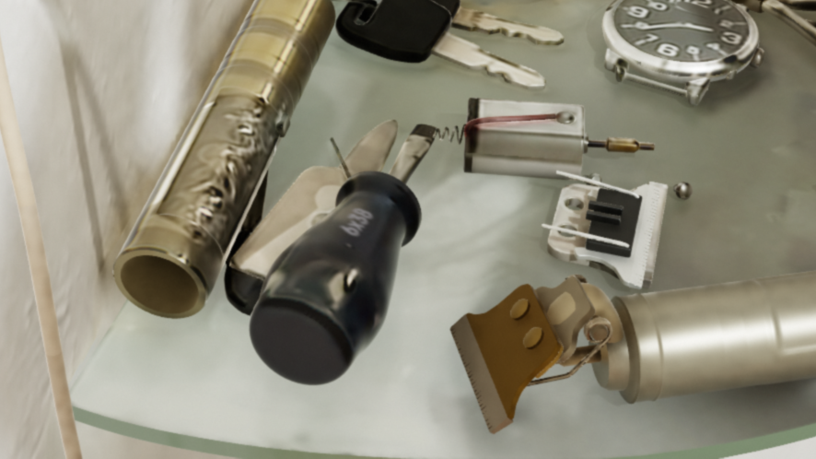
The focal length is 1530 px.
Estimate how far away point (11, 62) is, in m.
0.280
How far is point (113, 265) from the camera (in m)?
0.346
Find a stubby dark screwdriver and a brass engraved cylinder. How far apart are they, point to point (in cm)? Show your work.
Stubby dark screwdriver: pixel (294, 331), depth ≈ 32.5 cm
Brass engraved cylinder: pixel (207, 228), depth ≈ 34.9 cm
Gap in the image plane ≈ 3.0 cm
Depth gap = 34.9 - 32.5 = 2.4 cm
Total distance = sqrt(gap in the image plane^2 + depth gap^2) = sqrt(3.0^2 + 2.4^2) = 3.8 cm
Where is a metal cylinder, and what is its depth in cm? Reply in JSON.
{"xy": [754, 325], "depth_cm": 32.8}
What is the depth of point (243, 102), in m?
0.379
